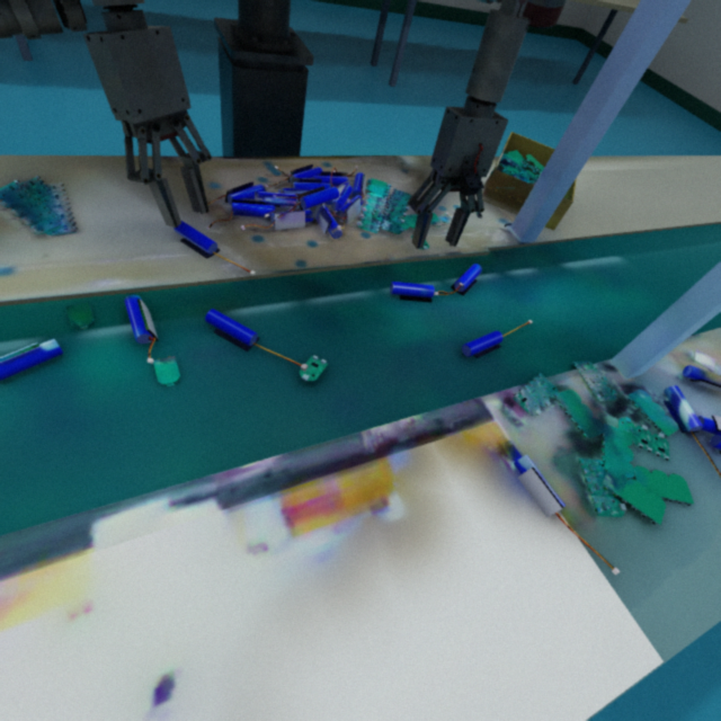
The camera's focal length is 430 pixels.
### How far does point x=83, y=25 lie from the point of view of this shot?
580 millimetres

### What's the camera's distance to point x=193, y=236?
614 millimetres

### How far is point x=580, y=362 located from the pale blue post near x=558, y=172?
330 millimetres

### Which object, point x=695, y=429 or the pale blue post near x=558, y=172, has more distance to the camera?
The pale blue post near x=558, y=172

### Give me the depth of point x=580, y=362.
652 millimetres

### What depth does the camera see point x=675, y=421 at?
615 millimetres

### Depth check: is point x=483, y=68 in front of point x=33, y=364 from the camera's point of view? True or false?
False

